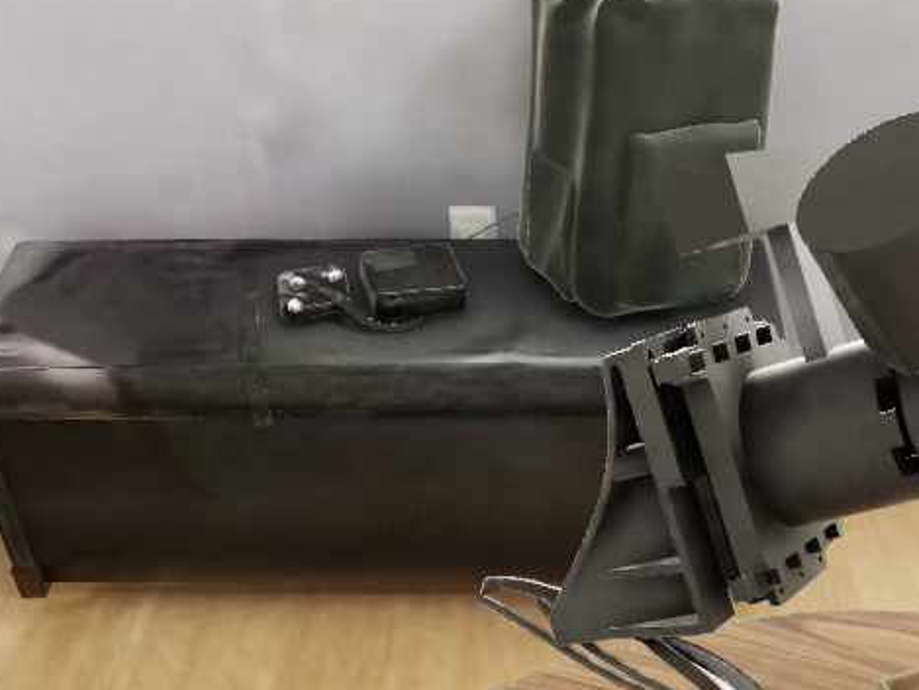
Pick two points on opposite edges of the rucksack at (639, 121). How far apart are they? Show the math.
Physical span ≈ 34.6 cm
Opposite edges: (529, 115), (767, 128)
Span in pixels = √((767 − 529)² + (128 − 115)²) = 238 px
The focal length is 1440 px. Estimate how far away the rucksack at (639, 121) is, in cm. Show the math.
Depth = focal length × physical span ÷ span in pixels = 1440 × 34.6 ÷ 238 = 209.3 cm
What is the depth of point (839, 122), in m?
2.231
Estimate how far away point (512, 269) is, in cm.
221.8
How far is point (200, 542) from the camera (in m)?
2.222
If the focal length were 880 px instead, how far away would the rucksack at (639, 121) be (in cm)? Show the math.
Depth = focal length × physical span ÷ span in pixels = 880 × 34.6 ÷ 238 = 127.9 cm
